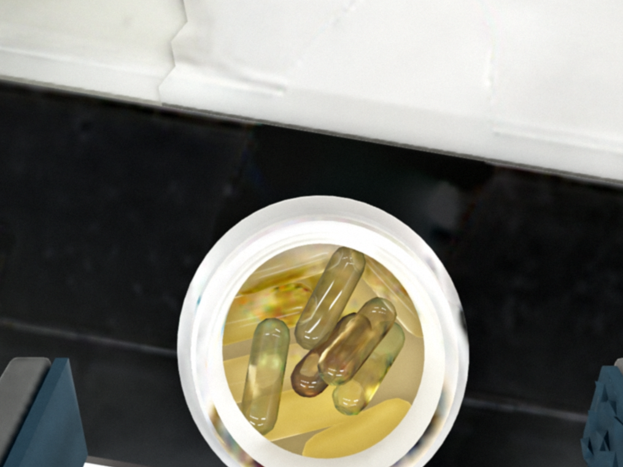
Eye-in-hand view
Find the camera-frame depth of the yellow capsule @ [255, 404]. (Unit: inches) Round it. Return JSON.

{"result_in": 5}

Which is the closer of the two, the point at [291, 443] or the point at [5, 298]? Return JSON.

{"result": "point at [291, 443]"}

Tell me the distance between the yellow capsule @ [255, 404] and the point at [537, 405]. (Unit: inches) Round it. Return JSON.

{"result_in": 3}

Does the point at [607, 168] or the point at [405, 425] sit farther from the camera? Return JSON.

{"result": "point at [607, 168]"}

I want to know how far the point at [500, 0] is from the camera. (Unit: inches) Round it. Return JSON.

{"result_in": 8}

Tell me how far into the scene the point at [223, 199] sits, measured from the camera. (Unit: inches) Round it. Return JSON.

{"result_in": 7}

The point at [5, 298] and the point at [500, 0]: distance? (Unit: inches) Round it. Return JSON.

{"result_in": 6}

